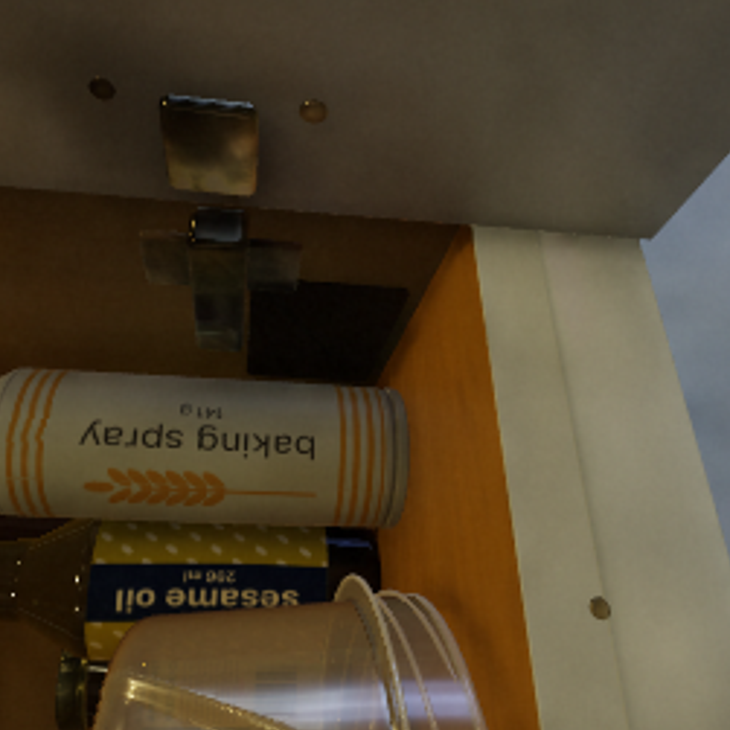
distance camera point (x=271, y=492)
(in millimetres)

It's roughly 221 millimetres from the lens.

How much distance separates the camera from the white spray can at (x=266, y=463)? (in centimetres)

The depth is 21.8 centimetres.

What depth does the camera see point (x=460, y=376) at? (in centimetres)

The depth is 18.1 centimetres.

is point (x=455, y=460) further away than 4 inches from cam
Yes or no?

yes

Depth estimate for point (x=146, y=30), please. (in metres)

It's about 0.115 metres away.

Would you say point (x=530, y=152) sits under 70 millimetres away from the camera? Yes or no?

no

